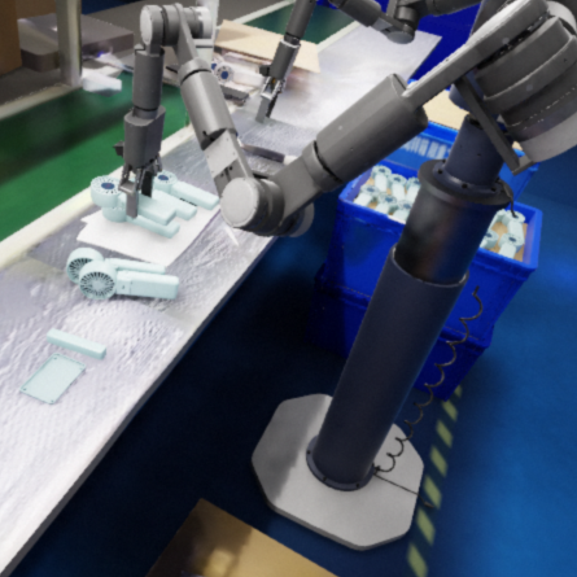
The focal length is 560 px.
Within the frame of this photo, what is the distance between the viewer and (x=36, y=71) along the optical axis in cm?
181.5

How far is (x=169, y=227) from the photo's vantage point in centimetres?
119.3

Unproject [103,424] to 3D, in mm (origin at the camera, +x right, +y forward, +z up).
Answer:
(-271, 792, -199)

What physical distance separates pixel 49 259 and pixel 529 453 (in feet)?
5.52

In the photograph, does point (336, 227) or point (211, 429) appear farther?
point (336, 227)

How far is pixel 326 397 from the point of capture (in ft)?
6.30

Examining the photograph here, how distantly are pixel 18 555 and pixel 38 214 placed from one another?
769mm

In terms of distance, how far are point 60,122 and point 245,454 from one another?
1.11m

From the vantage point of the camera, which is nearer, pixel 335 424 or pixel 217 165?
pixel 217 165

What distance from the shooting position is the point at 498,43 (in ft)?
2.12

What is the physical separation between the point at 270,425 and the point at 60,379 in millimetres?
1021

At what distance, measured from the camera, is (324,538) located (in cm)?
153.4

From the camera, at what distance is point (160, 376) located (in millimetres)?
897

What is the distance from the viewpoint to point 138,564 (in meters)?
1.36

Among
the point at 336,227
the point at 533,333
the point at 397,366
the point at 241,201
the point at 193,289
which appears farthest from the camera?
the point at 533,333

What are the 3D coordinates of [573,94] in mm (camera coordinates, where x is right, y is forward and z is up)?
(305, 654, 207)

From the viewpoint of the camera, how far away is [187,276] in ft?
3.66
